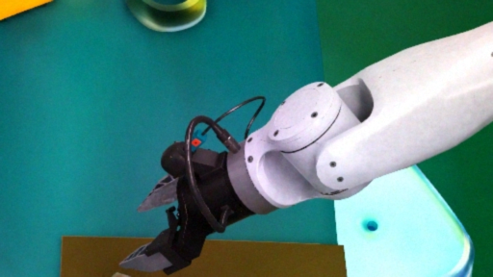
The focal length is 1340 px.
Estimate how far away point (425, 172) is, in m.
2.73
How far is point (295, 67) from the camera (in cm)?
185.5
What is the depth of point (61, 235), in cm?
162.3
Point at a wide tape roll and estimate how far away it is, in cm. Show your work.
Pixel: (164, 16)
Edges: (134, 15), (203, 15)
Apparent size = 203 - 134 = 69 px
Real size: about 9.8 cm
Depth = focal length * real size / apparent size = 1340 * 9.8 / 69 = 190.3 cm
